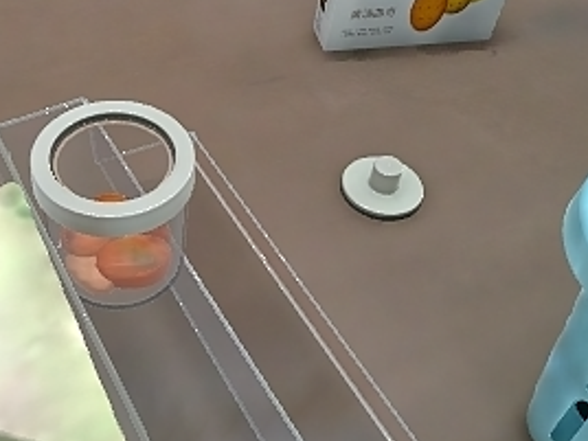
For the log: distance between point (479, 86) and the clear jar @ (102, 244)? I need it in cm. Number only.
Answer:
46.0
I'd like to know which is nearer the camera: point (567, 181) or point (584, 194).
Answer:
point (584, 194)
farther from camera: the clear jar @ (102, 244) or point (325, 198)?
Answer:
point (325, 198)
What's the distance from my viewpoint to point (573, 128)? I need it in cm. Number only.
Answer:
74.2
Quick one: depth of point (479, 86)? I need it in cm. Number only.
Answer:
76.3
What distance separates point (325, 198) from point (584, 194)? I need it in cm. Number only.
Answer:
25.1
